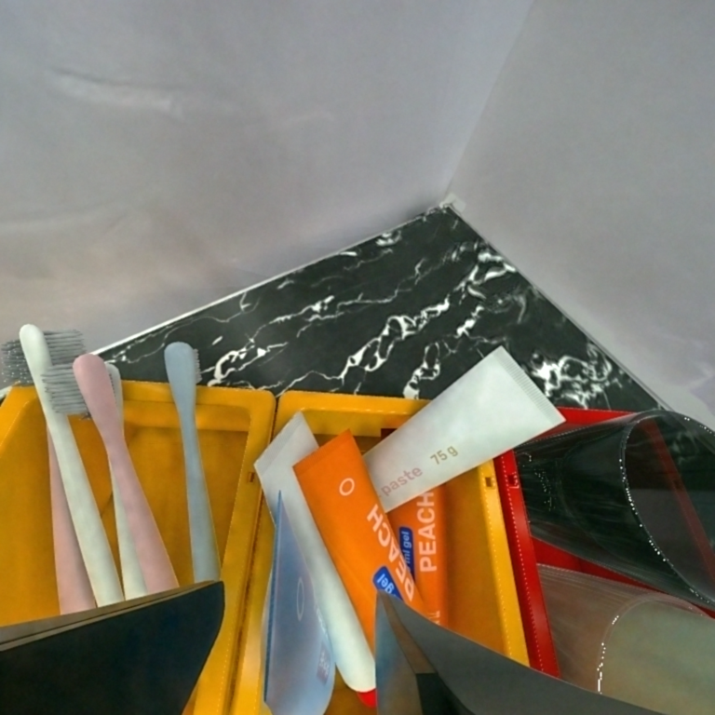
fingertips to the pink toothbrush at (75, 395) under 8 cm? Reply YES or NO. NO
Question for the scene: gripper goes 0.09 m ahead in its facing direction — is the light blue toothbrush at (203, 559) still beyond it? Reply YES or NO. NO
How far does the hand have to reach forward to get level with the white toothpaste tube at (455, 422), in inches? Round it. About 2 in, forward only.
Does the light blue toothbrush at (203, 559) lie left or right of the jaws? That's left.
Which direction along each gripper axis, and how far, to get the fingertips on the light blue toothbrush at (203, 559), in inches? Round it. Shift 3 in left, 2 in down and 2 in forward.
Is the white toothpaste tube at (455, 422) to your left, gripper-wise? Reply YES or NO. NO
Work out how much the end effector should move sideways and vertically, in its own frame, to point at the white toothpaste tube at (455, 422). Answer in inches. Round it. The alignment correction needed for the white toothpaste tube at (455, 422) in the gripper frame is 2 in right and 1 in up.
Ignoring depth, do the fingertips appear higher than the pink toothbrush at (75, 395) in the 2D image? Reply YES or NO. NO.
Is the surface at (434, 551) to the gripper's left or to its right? The answer is right.
